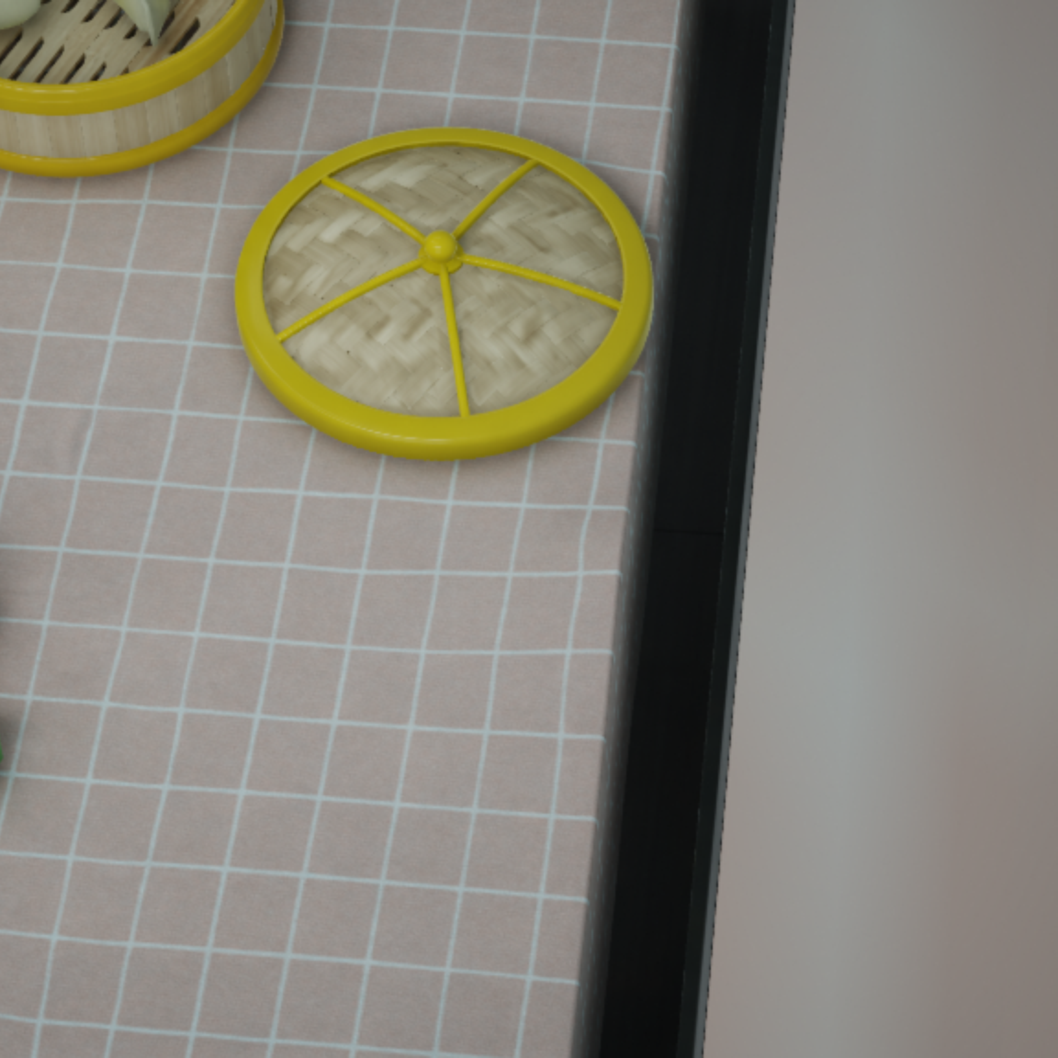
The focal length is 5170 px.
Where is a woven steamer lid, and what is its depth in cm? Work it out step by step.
Pixel: (362, 278)
Edge pixels: (235, 293), (653, 293)
Size in the image = 653 - 235 = 418 px
Actual size: about 22.0 cm
Distance = focal length * actual size / size in the image = 5170 * 22.0 / 418 = 272.1 cm
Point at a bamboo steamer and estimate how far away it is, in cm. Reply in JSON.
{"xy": [103, 116], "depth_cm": 277.0}
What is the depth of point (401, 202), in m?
2.73
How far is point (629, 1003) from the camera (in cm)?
334.1
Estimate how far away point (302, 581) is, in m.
2.62
